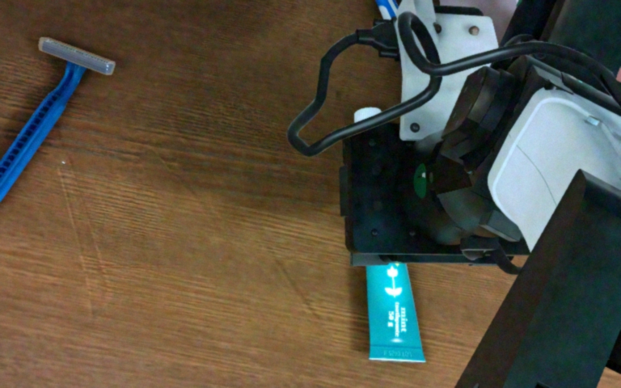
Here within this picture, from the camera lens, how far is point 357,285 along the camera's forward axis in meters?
1.181

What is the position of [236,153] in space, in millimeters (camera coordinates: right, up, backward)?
(-40, 22, -1187)

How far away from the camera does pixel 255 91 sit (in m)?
1.206

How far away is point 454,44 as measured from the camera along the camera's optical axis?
110.7cm

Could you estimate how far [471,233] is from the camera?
1.040 m

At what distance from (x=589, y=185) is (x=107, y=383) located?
453mm

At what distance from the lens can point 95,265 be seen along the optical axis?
1132mm

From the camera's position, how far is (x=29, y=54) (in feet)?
3.827

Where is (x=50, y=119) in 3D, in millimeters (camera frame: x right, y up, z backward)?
(-136, 39, -1145)

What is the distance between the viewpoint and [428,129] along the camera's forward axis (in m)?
1.088

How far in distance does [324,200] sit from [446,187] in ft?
0.599

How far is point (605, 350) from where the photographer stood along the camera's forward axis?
2.303 feet

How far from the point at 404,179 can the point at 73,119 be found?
195mm

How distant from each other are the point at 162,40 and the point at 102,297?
15.8cm

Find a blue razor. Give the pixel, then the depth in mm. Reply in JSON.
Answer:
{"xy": [22, 145], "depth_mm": 1135}

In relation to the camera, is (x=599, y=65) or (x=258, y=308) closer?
(x=599, y=65)

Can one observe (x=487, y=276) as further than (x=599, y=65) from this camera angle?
Yes

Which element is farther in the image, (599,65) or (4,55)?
(4,55)
